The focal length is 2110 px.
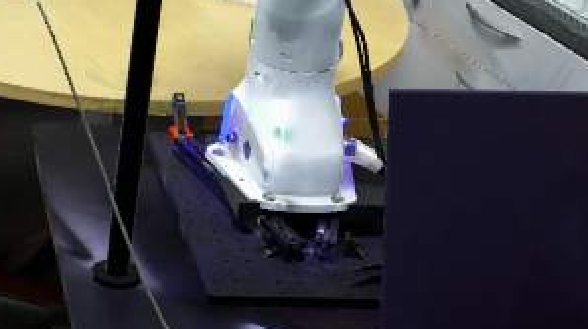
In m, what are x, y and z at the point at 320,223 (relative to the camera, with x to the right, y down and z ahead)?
(0.032, 0.071, 2.543)

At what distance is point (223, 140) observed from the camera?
2.658 meters

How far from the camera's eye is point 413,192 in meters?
2.169

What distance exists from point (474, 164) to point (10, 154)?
2631 millimetres

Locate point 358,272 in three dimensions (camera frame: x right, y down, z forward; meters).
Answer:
(0.076, 0.128, 2.493)

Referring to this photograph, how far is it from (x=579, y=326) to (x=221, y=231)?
49.4cm

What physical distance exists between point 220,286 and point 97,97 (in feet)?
2.632

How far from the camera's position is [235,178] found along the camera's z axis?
257.9cm

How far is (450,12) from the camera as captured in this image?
14.879ft

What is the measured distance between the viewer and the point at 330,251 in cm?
252.0

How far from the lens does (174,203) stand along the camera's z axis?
8.525 ft

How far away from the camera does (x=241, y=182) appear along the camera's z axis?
2.571 meters

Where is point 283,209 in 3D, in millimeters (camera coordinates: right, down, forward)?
(-13, 54, 2533)

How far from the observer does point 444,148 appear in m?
2.177

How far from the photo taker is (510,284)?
7.287ft
